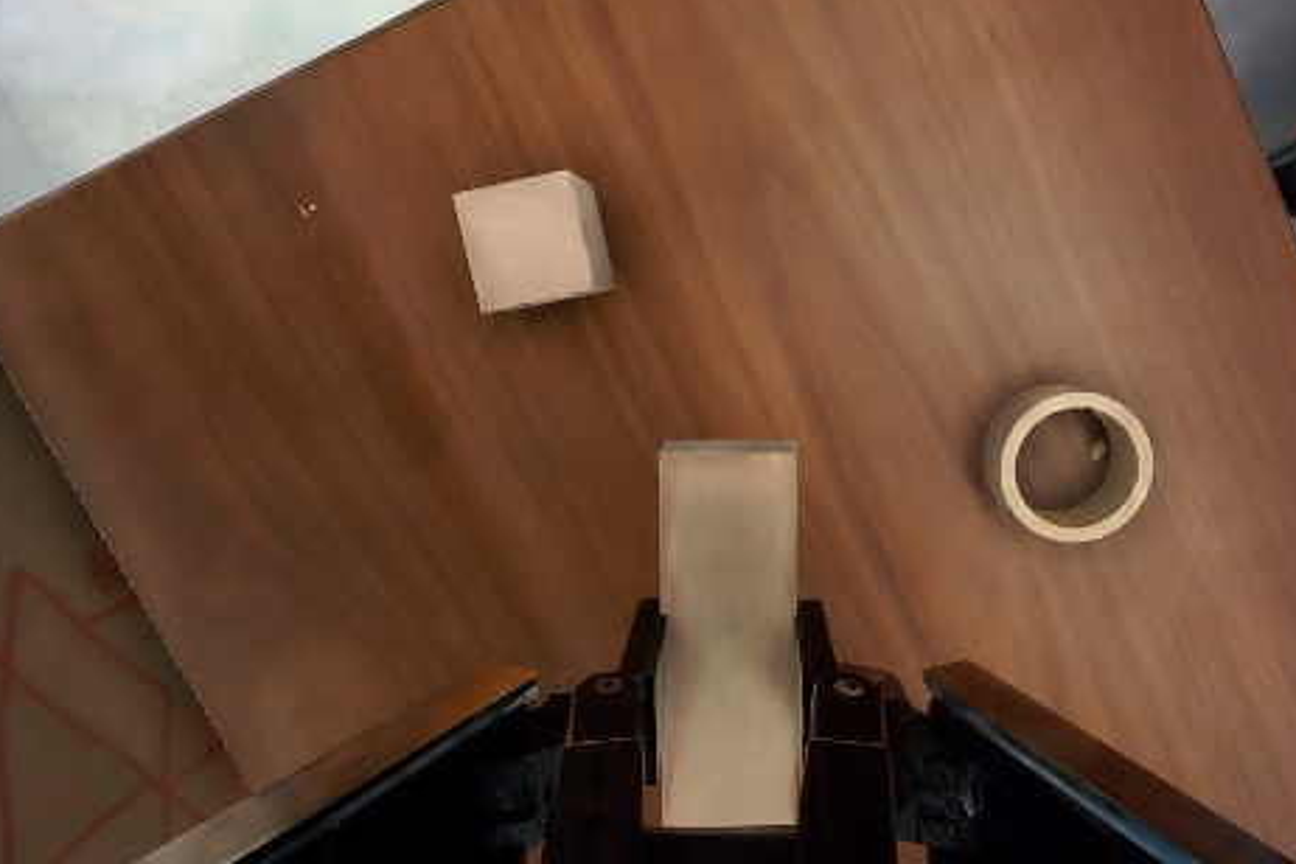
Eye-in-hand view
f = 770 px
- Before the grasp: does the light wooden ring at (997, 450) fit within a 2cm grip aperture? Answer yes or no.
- No
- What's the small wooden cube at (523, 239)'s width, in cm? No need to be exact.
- 3cm
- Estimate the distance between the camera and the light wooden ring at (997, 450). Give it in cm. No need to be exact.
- 21cm
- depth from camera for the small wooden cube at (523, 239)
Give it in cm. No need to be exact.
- 18cm
